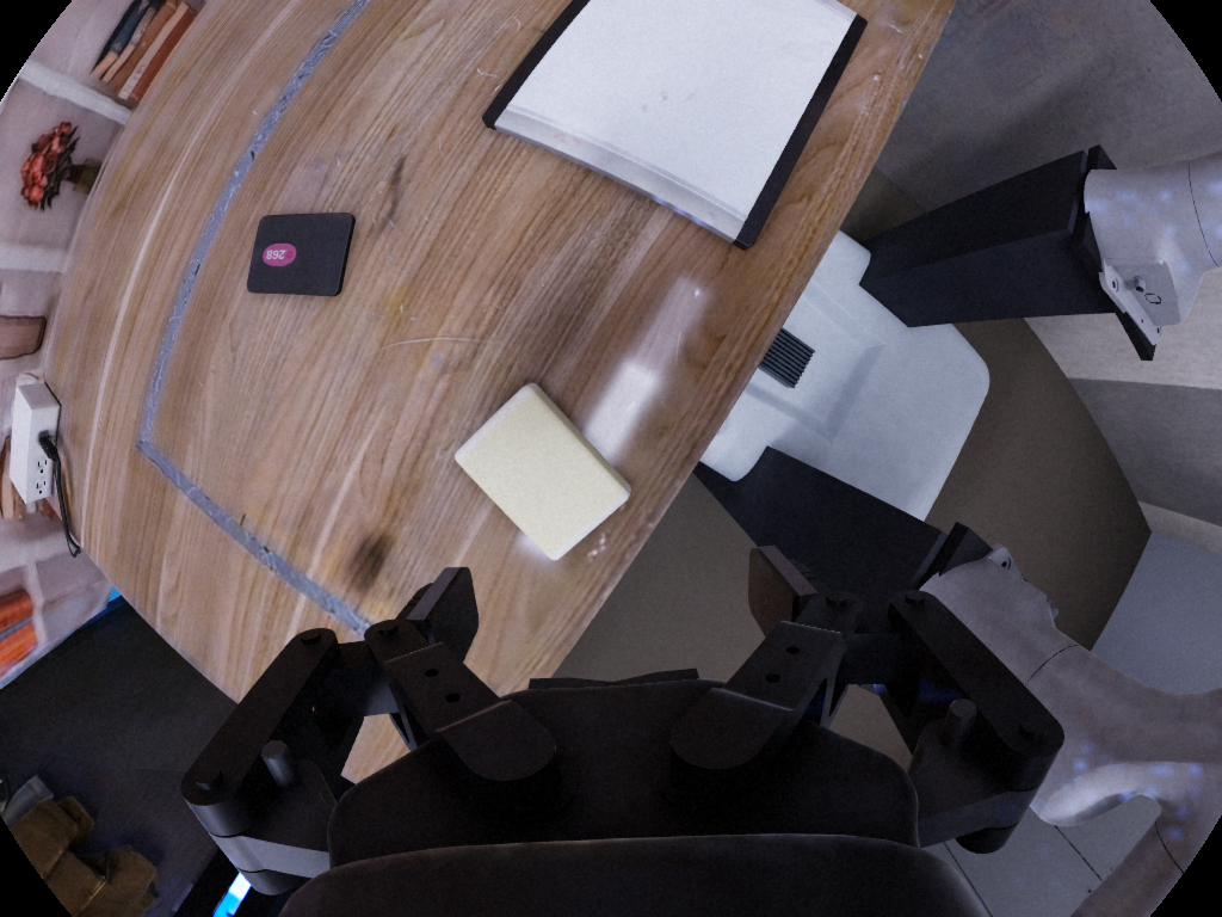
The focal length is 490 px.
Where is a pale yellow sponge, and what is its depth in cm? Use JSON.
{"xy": [555, 506], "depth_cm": 32.6}
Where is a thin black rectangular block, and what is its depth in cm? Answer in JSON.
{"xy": [307, 254], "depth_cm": 30.0}
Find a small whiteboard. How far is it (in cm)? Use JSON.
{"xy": [643, 75], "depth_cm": 27.8}
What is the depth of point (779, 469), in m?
0.749
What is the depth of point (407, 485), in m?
0.340
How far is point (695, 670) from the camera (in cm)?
8.3
